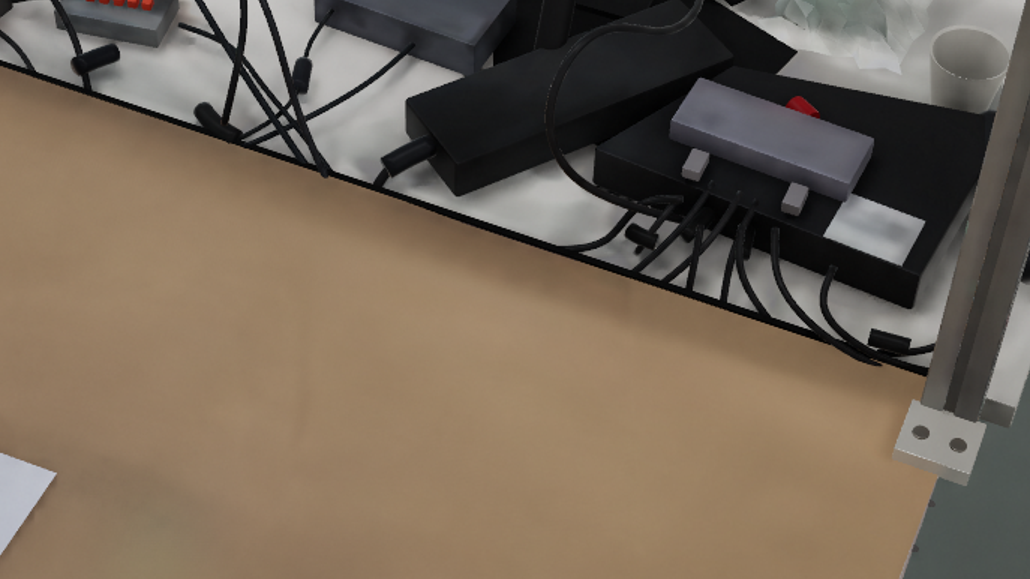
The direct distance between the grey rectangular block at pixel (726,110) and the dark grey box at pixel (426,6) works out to 0.3 m.
